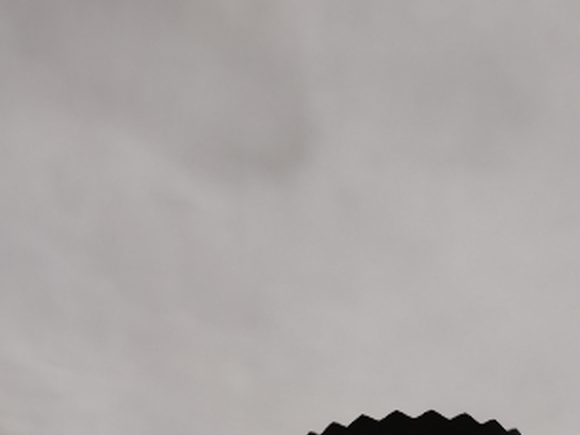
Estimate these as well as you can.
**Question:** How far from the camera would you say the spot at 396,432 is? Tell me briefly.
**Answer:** Roughly 10.6 cm.

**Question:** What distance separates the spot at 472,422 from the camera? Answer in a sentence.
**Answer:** It's 10.7 cm away.

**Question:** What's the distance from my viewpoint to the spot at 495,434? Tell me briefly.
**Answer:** Somewhere near 10.7 cm.

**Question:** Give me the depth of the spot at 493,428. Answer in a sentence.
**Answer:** It's roughly 10.8 cm from the lens.

